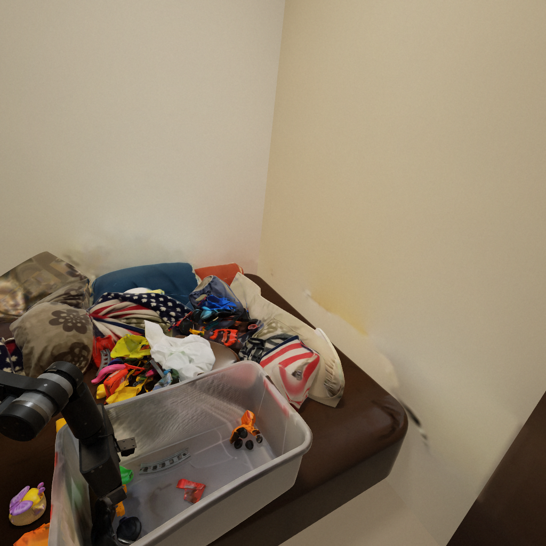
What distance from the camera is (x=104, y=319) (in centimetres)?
104.5

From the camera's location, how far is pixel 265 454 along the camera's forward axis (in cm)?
72.3

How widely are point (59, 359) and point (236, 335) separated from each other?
0.548m

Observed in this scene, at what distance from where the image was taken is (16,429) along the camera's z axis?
38.0 cm

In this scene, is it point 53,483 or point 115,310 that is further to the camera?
point 115,310

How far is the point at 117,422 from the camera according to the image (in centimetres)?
62.8

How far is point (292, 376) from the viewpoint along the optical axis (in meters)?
0.825

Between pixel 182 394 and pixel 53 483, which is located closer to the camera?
pixel 53 483

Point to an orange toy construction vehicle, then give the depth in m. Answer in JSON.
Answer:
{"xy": [248, 417], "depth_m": 0.781}

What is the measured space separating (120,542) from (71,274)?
1.084 meters

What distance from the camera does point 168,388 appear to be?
2.213 feet

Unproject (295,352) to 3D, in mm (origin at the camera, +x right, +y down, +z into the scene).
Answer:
(72, 254, 890)

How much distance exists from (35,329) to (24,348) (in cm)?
5.7

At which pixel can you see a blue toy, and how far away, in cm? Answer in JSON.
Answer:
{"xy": [225, 306], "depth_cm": 108.9}

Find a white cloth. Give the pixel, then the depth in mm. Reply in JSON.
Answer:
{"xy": [184, 358], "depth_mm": 844}

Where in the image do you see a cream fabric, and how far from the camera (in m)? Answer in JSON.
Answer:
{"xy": [267, 313], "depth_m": 1.065}

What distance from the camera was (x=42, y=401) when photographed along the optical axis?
40.0cm

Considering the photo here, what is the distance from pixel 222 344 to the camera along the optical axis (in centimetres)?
104.4

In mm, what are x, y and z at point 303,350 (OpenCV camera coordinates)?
(98, 252, 906)

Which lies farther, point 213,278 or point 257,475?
point 213,278

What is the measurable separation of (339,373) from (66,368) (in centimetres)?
69.9
